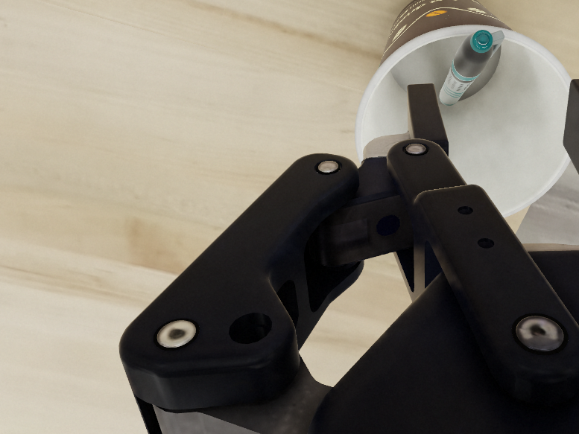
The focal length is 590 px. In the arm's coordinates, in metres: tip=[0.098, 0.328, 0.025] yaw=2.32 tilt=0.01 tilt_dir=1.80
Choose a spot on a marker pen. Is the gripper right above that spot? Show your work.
Marker pen: pixel (450, 90)
Going straight down, the gripper lands at: (478, 60)
Gap right in the picture ≈ -0.003 m
Gap up in the picture ≈ -0.037 m
Picture right, in the arm's axes = (cos(yaw), sin(yaw)) = (cos(2.32), sin(2.32)) = (-0.681, 0.732)
Picture up, in the arm's axes = (-sin(yaw), cos(yaw)) = (-0.732, -0.681)
Move = gap right × picture right + gap up × picture up = -0.003 × (-0.681, 0.732) + (-0.037) × (-0.732, -0.681) = (0.029, 0.023) m
Goal = tip + move = (0.098, 0.328) + (0.029, 0.023) = (0.127, 0.351) m
Distance to move = √(0.029² + 0.023²) = 0.037 m
Lined up (within 0.02 m)? 0.037 ≥ 0.02, so no
